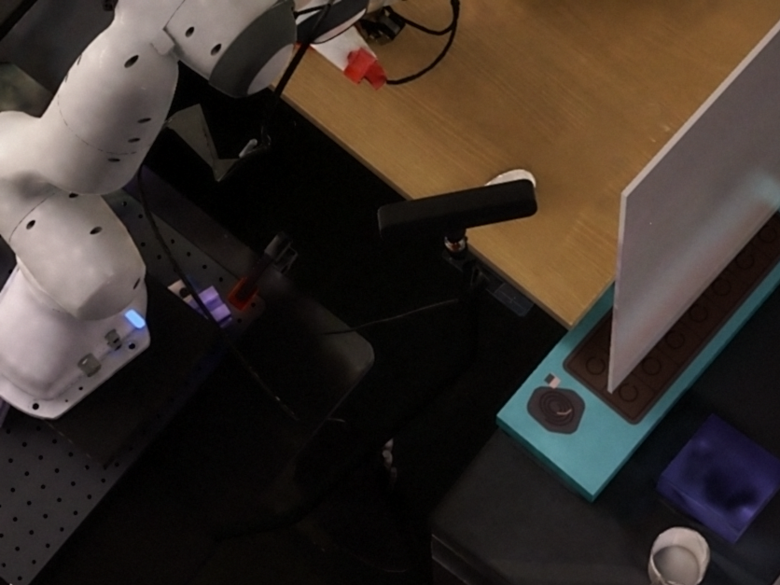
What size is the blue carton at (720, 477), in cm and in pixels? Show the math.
Actual size: about 12.4 cm
Opposite edges: (681, 449), (763, 507)
Apparent size = sqrt((763 - 681)^2 + (507 - 449)^2) = 100 px
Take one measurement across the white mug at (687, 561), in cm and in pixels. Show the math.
Actual size: about 7.5 cm
Opposite edges: (649, 560), (708, 563)
Apparent size = sqrt((708 - 649)^2 + (563 - 560)^2) = 59 px
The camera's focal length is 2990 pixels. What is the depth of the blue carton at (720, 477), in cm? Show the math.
Distance = focal length * actual size / apparent size = 2990 * 12.4 / 100 = 370.8 cm
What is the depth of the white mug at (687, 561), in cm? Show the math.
Distance = focal length * actual size / apparent size = 2990 * 7.5 / 59 = 380.1 cm
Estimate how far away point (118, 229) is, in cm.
319.1
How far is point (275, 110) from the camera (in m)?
4.448
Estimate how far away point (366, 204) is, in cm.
441.8
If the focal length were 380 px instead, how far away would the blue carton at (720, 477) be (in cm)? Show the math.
Distance = focal length * actual size / apparent size = 380 * 12.4 / 100 = 47.1 cm
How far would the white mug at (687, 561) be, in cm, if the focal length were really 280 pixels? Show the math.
Distance = focal length * actual size / apparent size = 280 * 7.5 / 59 = 35.6 cm
